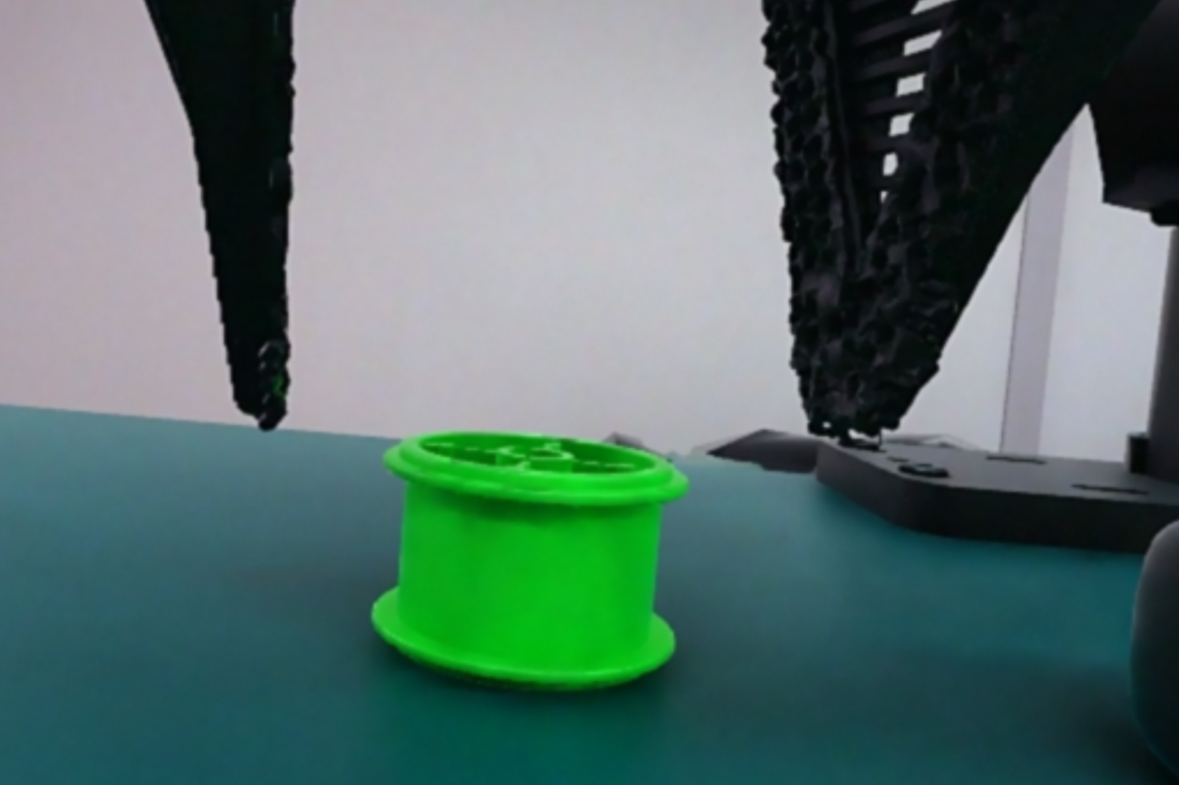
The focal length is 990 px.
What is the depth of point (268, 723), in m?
0.09
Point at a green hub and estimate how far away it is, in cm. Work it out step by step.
Pixel: (534, 610)
Edges: (401, 549), (655, 574)
Apparent size = √((655 - 401)² + (574 - 549)²) = 255 px
True size ≈ 2.7 cm
Depth = focal length × true size / apparent size = 990 × 2.7 / 255 = 10.5 cm
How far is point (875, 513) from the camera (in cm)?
21.1
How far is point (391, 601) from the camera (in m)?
0.12
